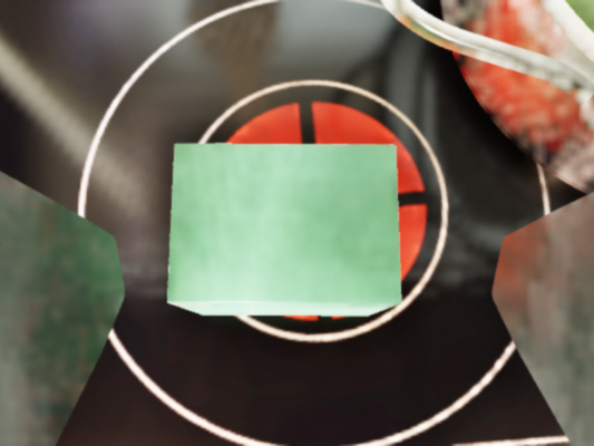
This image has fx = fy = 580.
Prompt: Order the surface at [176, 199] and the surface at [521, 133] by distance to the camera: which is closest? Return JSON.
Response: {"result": "surface at [176, 199]"}

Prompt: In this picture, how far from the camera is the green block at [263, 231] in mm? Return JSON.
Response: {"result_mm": 94}

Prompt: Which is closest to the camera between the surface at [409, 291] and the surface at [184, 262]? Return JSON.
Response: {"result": "surface at [184, 262]"}

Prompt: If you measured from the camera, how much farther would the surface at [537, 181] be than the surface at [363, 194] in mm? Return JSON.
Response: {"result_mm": 41}

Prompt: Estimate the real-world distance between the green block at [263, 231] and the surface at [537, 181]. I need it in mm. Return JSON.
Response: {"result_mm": 75}

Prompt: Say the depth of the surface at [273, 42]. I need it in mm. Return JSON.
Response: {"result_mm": 143}

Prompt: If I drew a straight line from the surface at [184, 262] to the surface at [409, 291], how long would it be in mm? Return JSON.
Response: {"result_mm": 58}

